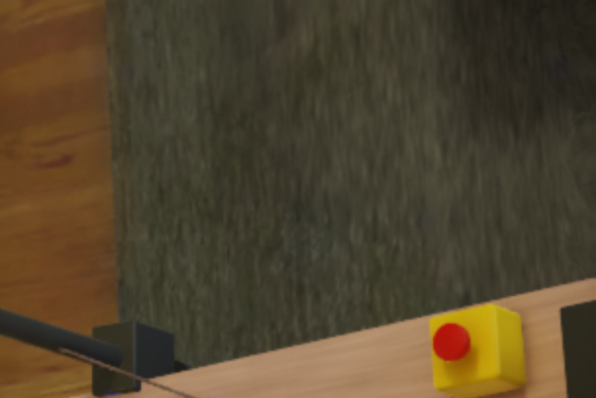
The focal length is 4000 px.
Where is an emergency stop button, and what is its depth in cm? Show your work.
Pixel: (477, 357)
Edge pixels: (431, 355), (523, 348)
Size in the image = √((523 − 431)² + (355 − 348)²) = 92 px
Actual size ≈ 9.5 cm
Depth = focal length × actual size / size in the image = 4000 × 9.5 / 92 = 413.0 cm
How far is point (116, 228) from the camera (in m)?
5.52
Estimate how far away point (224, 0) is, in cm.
549.9
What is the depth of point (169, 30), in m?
5.55
